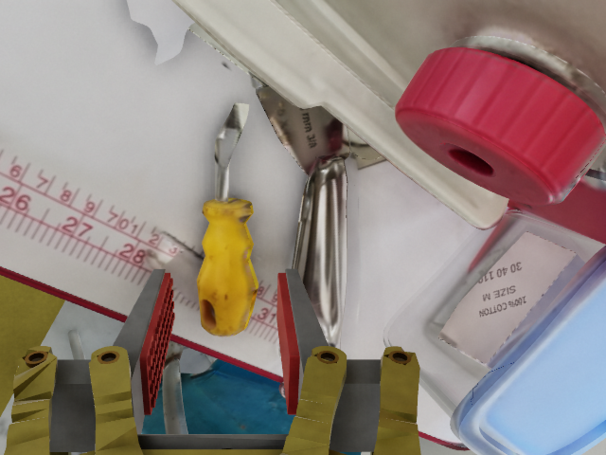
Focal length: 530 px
By how much, and which way, is the spot at [553, 335] off to the side of the gripper?

Right: 14 centimetres

Which way should you move, and how far in each direction, so you point directly at the spot at [168, 212]?

Left: 2 centimetres; up: 3 centimetres

What's the distance from my viewpoint to the yellow stubby screwdriver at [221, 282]?

Approximately 22 centimetres

Aligning with the spot at [528, 380]. Lateral correction? Vertical correction?

Right: 14 centimetres; down: 5 centimetres

